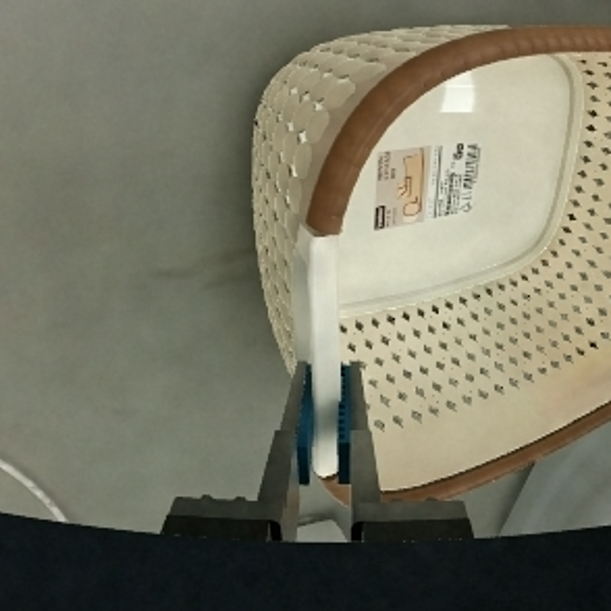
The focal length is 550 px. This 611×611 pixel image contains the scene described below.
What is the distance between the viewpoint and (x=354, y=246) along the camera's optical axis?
34.7 centimetres

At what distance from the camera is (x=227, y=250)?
334 mm

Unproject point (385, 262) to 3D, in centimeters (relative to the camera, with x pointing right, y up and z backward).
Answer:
(5.3, 2.9, -36.5)

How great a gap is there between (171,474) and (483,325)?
0.268 meters

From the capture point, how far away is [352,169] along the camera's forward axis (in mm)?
148

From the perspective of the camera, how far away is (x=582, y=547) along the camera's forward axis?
0.094m

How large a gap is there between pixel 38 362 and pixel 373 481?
26.8 centimetres

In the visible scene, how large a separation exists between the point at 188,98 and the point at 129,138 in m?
0.037

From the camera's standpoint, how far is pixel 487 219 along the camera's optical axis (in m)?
0.375

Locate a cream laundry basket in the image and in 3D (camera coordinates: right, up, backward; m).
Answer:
(364, 123), at (0.016, 0.049, -0.144)

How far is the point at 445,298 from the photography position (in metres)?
0.395

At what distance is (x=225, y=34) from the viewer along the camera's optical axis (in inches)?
10.34

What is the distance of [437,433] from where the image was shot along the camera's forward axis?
0.994 feet

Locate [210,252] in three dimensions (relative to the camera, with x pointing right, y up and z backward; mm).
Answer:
(-57, 32, -331)

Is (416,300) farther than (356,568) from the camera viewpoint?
Yes

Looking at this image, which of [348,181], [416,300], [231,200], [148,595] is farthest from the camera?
[416,300]

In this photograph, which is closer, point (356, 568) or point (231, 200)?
point (356, 568)

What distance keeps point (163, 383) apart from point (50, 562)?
10.89 inches
